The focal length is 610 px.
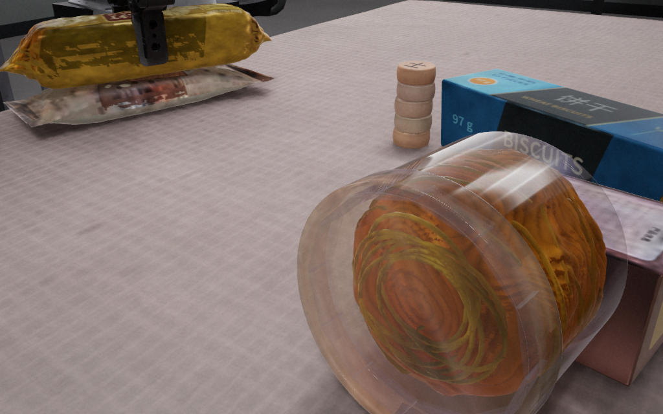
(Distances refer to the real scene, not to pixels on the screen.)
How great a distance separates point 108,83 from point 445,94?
0.251m

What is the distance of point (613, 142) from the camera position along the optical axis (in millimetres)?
298

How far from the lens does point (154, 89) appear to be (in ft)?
1.540

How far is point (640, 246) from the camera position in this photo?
206 millimetres

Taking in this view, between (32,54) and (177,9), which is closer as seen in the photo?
(32,54)

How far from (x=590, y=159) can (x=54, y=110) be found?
0.352 meters

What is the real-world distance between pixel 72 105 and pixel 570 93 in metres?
0.333

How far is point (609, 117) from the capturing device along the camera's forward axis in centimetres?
32.0

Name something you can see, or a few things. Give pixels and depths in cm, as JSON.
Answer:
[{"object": "golden snack packet", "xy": [218, 43], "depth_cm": 48.5}]

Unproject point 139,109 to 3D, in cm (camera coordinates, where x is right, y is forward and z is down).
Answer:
(-14.6, 46.7, -7.4)

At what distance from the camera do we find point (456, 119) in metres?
0.390

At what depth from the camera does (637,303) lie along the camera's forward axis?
19.9cm

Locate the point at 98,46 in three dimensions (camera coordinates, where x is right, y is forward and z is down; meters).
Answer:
(-0.166, 0.436, -0.114)

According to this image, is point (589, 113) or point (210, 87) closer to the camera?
point (589, 113)

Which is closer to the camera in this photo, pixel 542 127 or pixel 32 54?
pixel 542 127

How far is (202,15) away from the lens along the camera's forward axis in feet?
1.556

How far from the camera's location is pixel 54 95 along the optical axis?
0.453 metres

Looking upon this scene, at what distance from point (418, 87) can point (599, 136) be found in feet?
0.405
